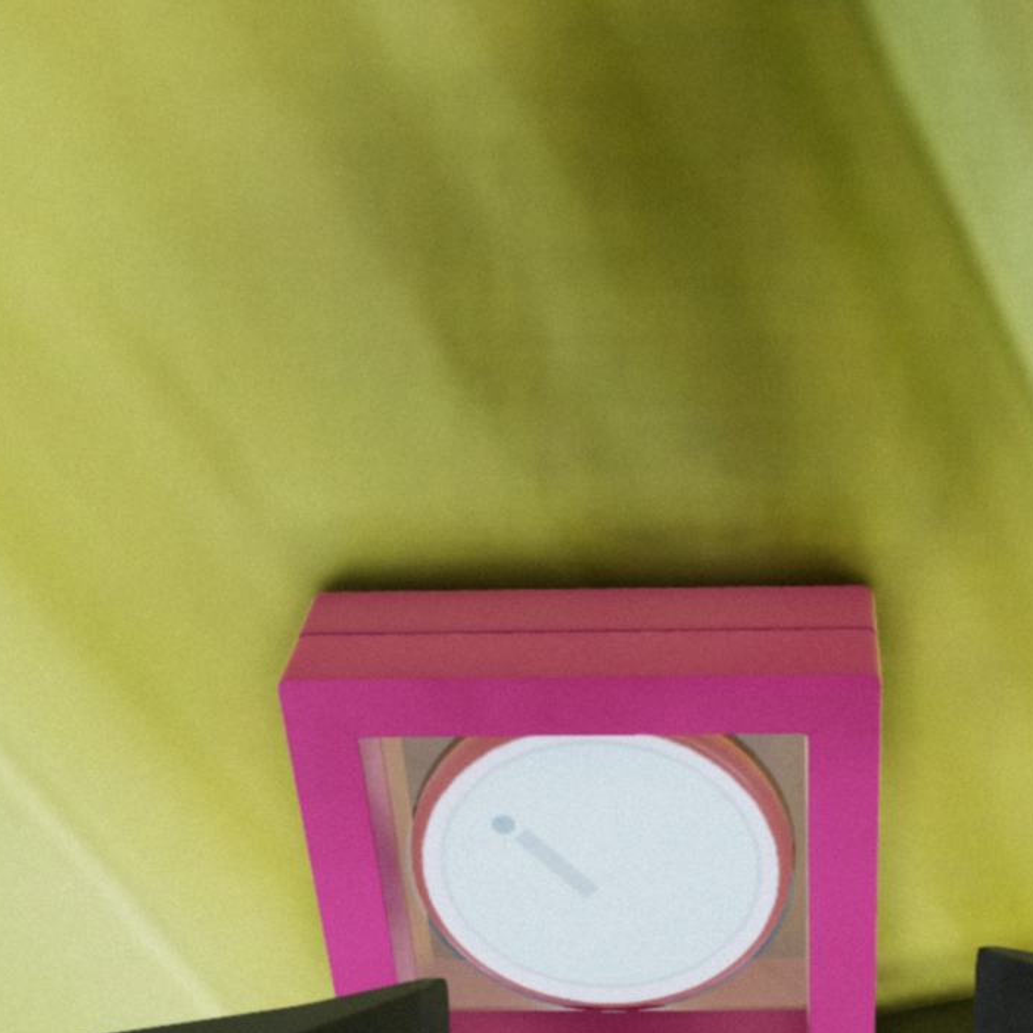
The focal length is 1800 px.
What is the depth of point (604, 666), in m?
0.200
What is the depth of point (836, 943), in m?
0.217
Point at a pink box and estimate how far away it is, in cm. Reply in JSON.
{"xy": [730, 722], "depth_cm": 20.1}
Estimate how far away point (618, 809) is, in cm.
21.7
